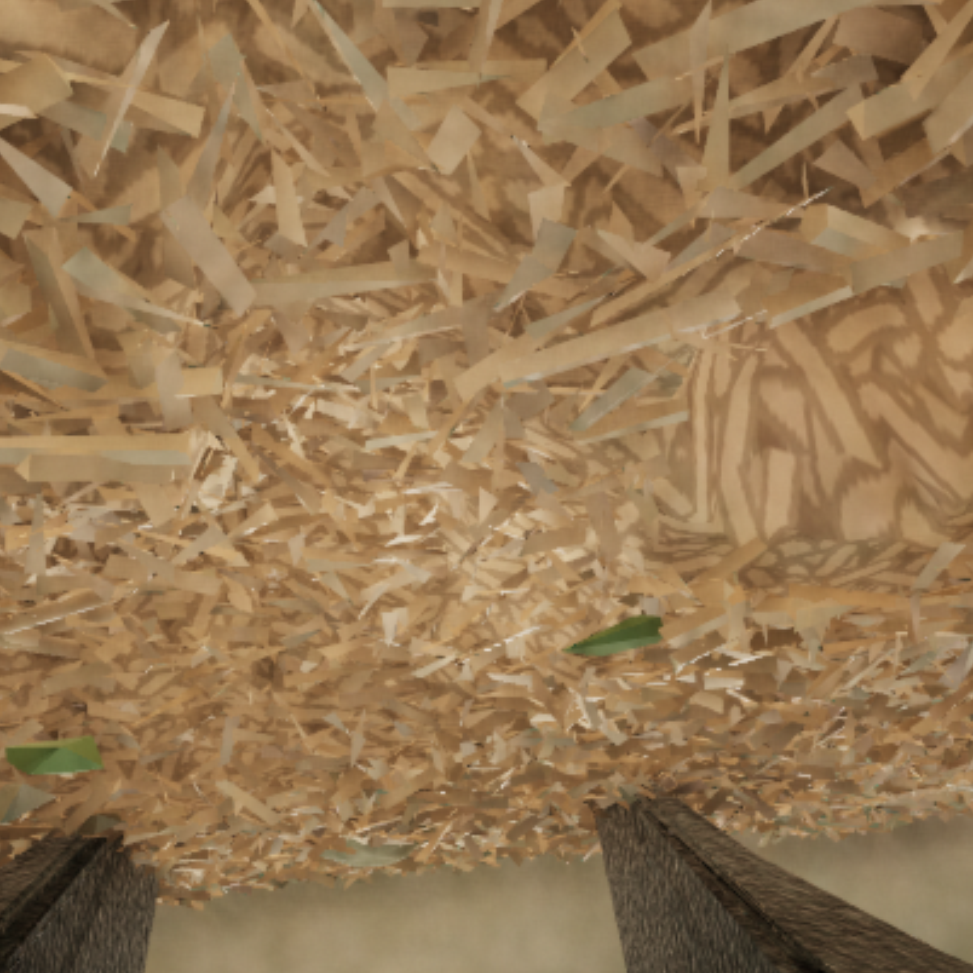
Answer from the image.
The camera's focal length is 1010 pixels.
Question: Compute the distance from the fingertips to point (858, 833). (Unit: mm)
Answer: 107

Question: How far would the fingers have to move in a straight line to touch point (441, 918) in mm?
Answer: 68

Question: Give me the side offset to point (337, 923), measured from the fingertips. (Unit: mm)
Answer: left 9

Question: Measured only along the gripper's pointing direction, how far away from the fingertips is point (337, 923) in mm?
Answer: 6

